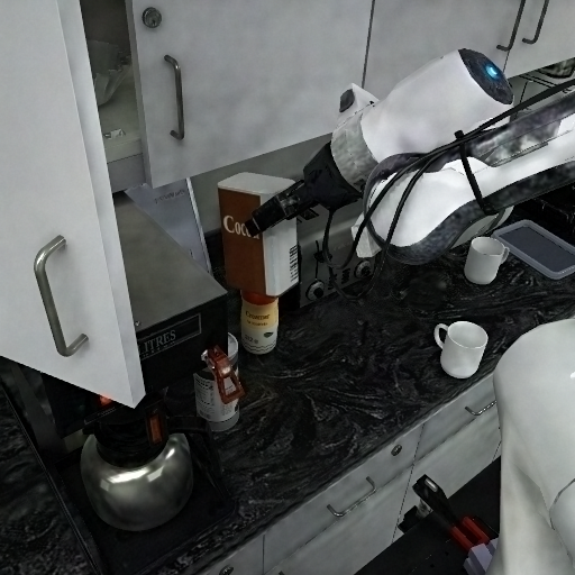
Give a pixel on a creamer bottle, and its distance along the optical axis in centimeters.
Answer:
[253,338], 121.6 centimeters

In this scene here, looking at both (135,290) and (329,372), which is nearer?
(135,290)

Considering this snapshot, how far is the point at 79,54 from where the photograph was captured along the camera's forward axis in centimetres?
36.2

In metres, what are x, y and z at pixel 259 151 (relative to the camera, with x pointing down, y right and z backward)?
(-0.212, -0.043, -0.948)

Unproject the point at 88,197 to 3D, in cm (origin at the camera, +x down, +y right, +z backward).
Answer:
(-6.2, -13.6, -41.6)

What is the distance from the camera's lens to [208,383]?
1.016 m

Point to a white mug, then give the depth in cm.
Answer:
[462,362], 118.5 cm

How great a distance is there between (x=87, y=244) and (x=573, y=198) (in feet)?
4.744

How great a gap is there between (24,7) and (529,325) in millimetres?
1245

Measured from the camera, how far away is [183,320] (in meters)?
0.683

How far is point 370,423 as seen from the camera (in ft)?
3.686

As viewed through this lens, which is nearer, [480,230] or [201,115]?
[480,230]

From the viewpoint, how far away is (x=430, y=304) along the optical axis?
1.396 m

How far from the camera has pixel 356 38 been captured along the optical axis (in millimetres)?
950

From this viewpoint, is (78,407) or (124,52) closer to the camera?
(78,407)

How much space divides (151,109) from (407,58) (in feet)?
1.593

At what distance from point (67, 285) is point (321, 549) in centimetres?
94.5

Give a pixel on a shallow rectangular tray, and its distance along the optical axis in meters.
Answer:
(554, 249), 1.586 meters

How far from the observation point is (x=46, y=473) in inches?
39.20

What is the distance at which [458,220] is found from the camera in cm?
50.8

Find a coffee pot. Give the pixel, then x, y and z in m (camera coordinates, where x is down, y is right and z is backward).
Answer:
(125,484), at (0.281, -0.232, -0.869)
